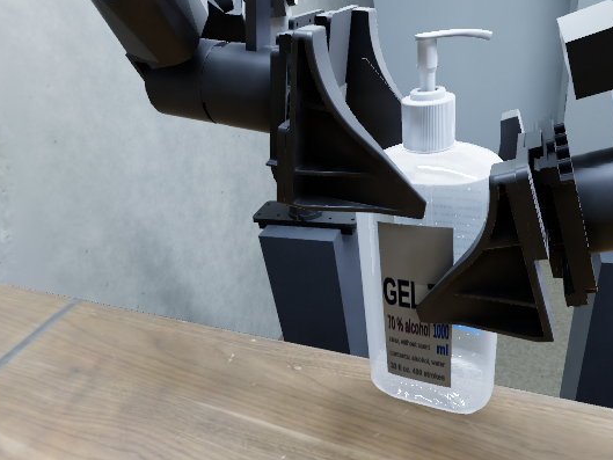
Q1. How far into the scene is the point at (x=461, y=424), counting from the camera? Roughly is fine.
A1. 41cm

Q2. Tell me the distance between the camera and the point at (x=303, y=442). Roughly is fine.
A2. 42cm

Q3. If I'm looking through this camera, how far away is the point at (x=232, y=379)? Roughly is fine.
A3. 50cm

Q4. For this image, determine the depth of the point at (x=315, y=167). Roughly is fine.
A4. 26cm

